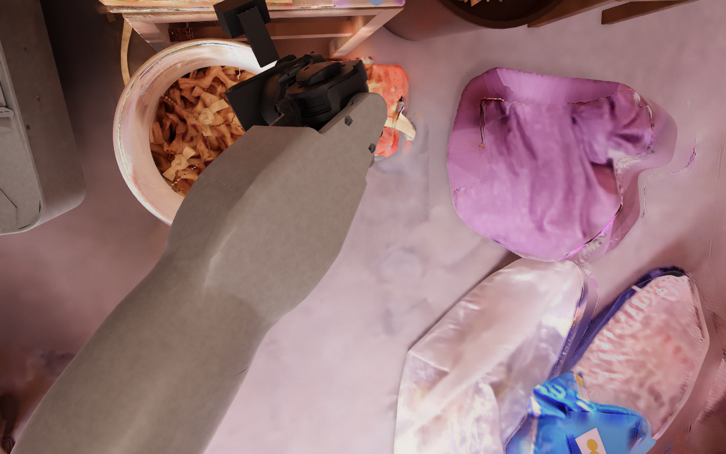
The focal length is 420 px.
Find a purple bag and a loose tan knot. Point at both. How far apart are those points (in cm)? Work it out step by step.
Purple bag: pixel (527, 153), depth: about 100.1 cm
Loose tan knot: pixel (202, 118), depth: about 74.4 cm
Difference in the image plane: about 66.8 cm
Depth difference = 100.1 - 74.4 = 25.7 cm
Straight-line distance = sqrt(difference in the image plane^2 + depth difference^2) = sqrt(66.8^2 + 25.7^2) = 71.6 cm
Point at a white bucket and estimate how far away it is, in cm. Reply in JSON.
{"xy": [143, 185], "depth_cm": 65.3}
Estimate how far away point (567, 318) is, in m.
1.223
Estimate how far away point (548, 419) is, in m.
1.237
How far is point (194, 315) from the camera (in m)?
0.257
